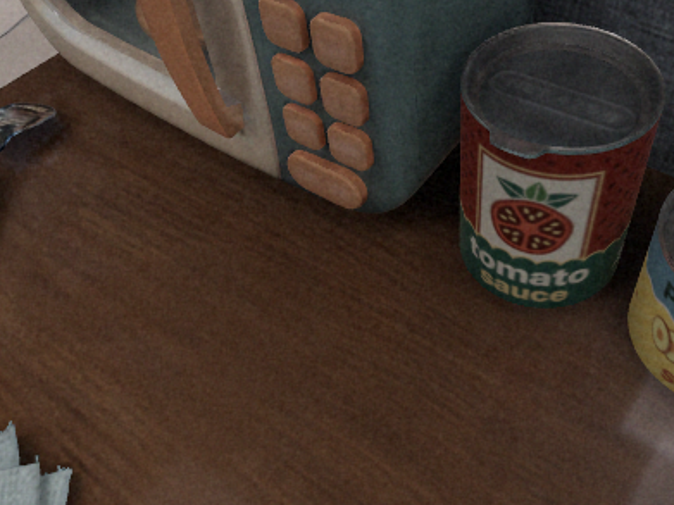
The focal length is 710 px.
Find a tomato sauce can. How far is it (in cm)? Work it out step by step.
Location: (566, 228)
Opposite edges: (460, 195), (630, 217)
Apparent span = sqrt((630 - 460)^2 + (217 - 195)^2) = 171 px
Physical span ≈ 6.0 cm
Depth = focal length * physical span / apparent span = 710 * 6.0 / 171 = 24.9 cm
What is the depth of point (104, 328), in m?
0.27
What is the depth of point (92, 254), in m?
0.29
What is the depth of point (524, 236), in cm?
24.3
